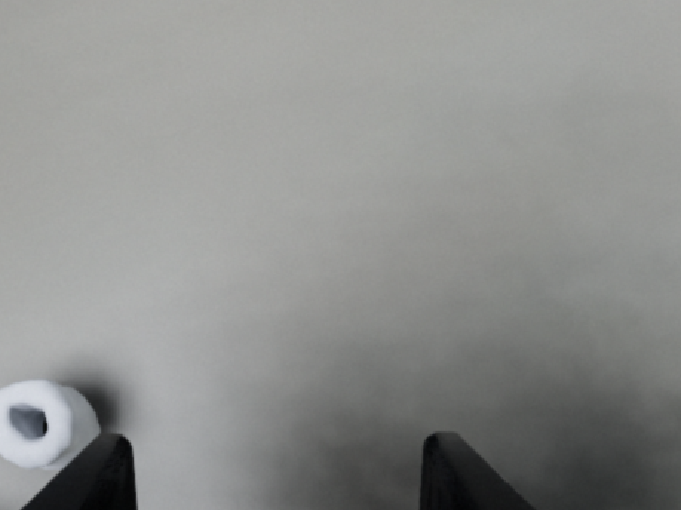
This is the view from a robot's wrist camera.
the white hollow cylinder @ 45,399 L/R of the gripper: Left
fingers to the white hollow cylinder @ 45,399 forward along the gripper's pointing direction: 1.7 inches
